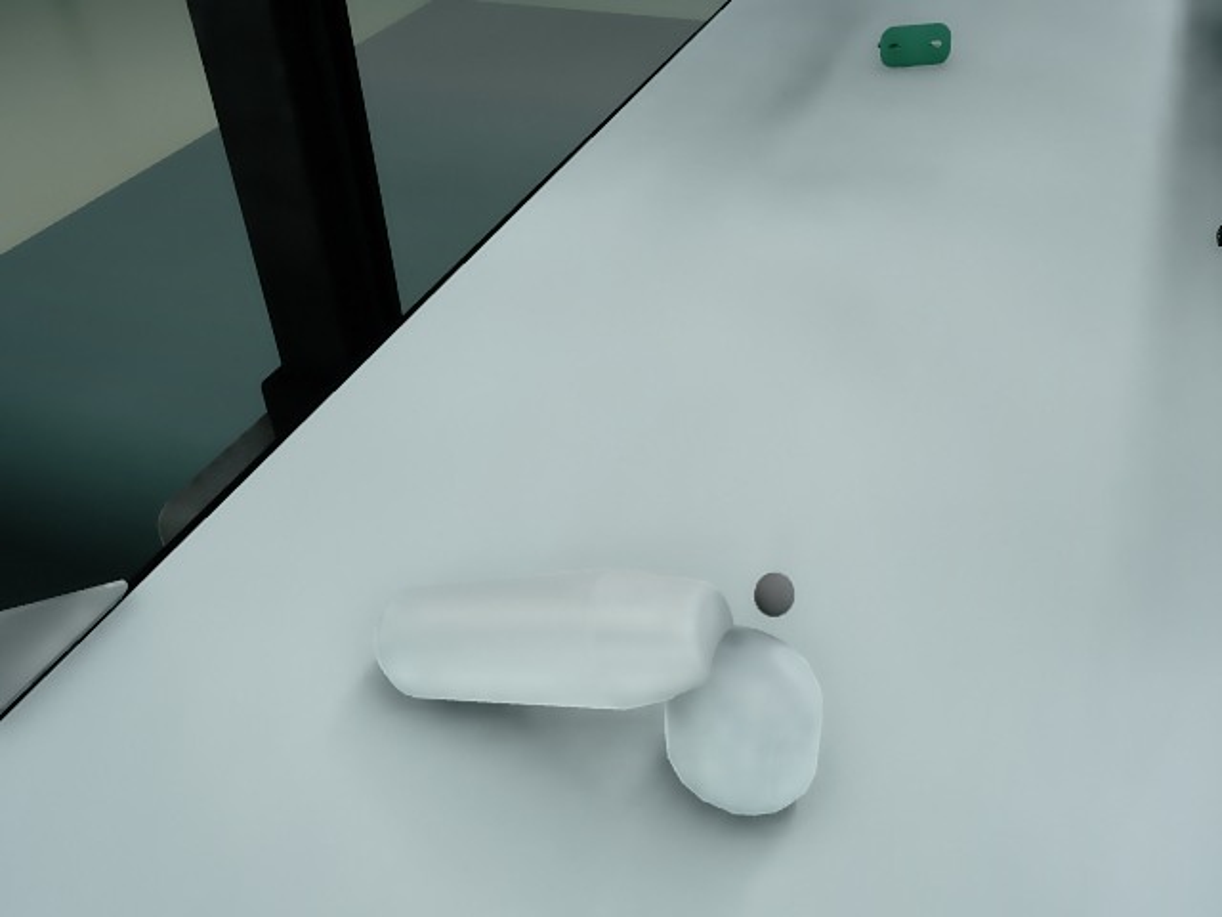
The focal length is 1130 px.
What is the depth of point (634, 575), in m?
0.274
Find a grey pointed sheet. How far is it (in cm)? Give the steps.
Pixel: (23, 644)
Opposite edges: (23, 605), (66, 651)
Apparent size = √((66 - 23)² + (651 - 605)²) = 63 px
True size ≈ 1.9 cm
Distance from the camera = focal length × true size / apparent size = 1130 × 1.9 / 63 = 34.1 cm
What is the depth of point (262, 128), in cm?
109.3
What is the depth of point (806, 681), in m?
0.265
